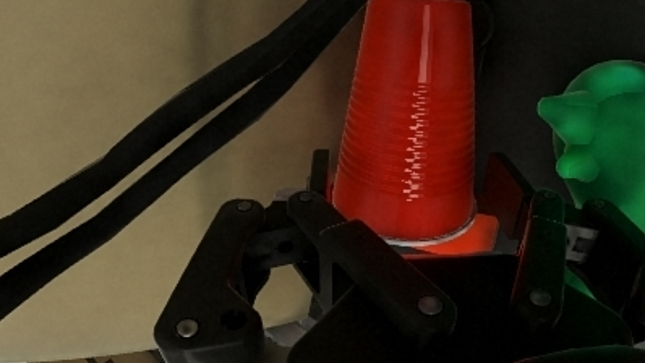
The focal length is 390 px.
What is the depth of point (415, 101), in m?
0.145
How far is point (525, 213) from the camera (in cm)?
12.9
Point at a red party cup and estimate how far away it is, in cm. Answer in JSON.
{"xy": [431, 78], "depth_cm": 14.2}
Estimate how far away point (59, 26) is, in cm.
11.0
